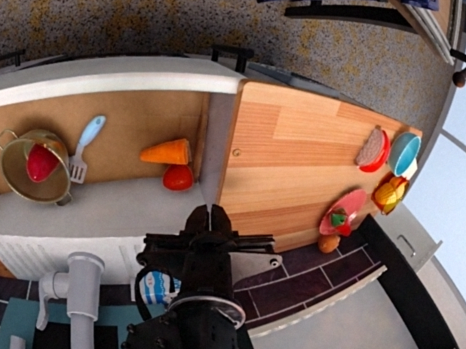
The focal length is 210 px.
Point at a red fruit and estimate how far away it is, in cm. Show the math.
Position in the image: (181, 174)
Edges: (163, 177), (193, 177)
Size in the image = 193 - 163 = 30 px
Real size: about 3.8 cm
Distance from the camera = focal length * real size / size in the image = 210 * 3.8 / 30 = 26.6 cm
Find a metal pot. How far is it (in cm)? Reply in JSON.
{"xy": [16, 169], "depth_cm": 17.4}
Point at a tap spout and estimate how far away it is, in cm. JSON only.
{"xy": [82, 327], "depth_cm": 14.1}
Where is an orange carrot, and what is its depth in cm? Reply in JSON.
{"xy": [179, 148], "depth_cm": 23.7}
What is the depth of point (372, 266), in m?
0.299
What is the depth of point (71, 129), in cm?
19.7
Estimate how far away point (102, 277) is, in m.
0.241
